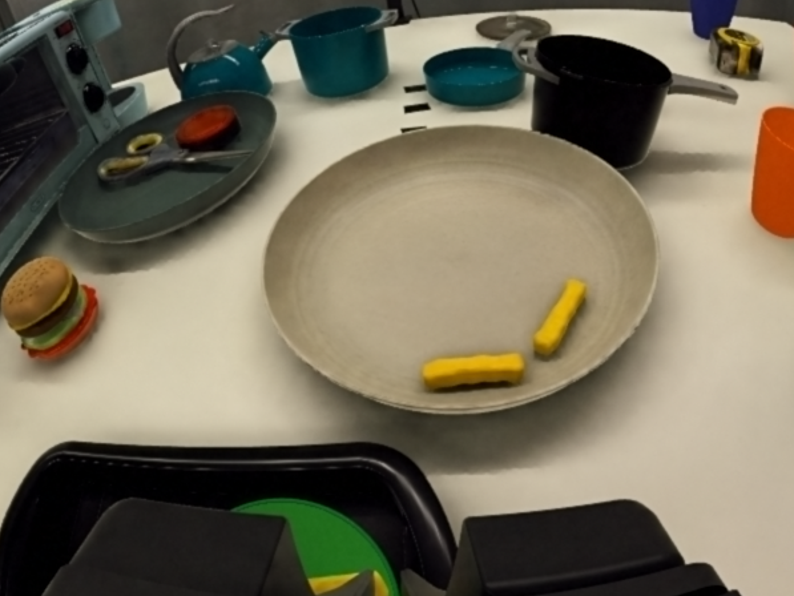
[INFO] gripper-frame in-plane gripper move to the beige round dish seen at (430, 289): 26mm to the right, then 38mm up
[INFO] TCP correction for the black pot seen at (608, 75): 202mm to the right, then 199mm up
[INFO] TCP to the beige round dish seen at (430, 289) along tool axis: 188mm
